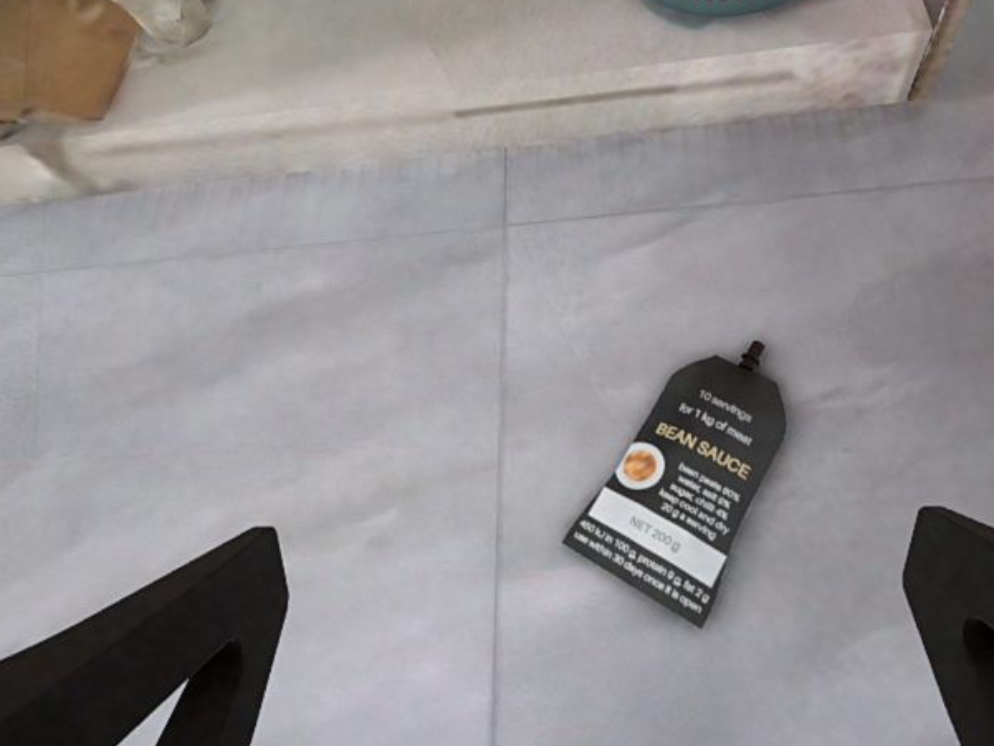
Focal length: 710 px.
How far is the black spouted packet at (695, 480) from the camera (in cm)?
53.2
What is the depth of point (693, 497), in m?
0.512
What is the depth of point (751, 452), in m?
0.524
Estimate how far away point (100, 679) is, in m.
0.063
